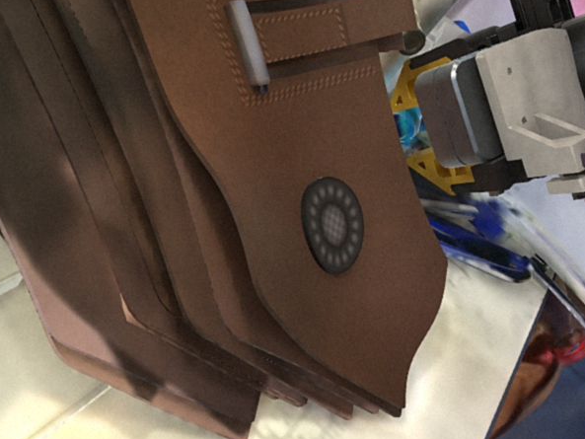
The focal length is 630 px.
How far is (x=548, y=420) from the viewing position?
0.740 metres

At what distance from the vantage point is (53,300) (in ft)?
0.493

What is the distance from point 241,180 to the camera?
180 millimetres

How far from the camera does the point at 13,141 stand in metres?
0.154

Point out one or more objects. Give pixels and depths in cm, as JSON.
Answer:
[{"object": "blue thread snips", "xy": [496, 255], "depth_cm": 35.4}]

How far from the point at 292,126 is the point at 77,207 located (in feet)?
0.259

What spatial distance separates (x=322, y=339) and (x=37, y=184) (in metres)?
0.102

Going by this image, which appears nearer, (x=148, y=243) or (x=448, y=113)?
(x=148, y=243)

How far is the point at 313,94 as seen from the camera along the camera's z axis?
0.217 m

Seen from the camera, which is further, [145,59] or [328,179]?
[328,179]

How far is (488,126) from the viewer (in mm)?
248

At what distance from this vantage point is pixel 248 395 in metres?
0.202

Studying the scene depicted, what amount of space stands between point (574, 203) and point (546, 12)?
184mm

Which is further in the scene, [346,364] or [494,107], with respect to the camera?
[494,107]

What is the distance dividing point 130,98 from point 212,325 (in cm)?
6.7

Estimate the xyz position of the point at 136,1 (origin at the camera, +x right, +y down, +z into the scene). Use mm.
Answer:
(-42, -59, 168)

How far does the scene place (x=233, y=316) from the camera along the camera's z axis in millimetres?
185

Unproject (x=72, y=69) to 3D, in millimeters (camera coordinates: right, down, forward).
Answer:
(-60, -41, 169)
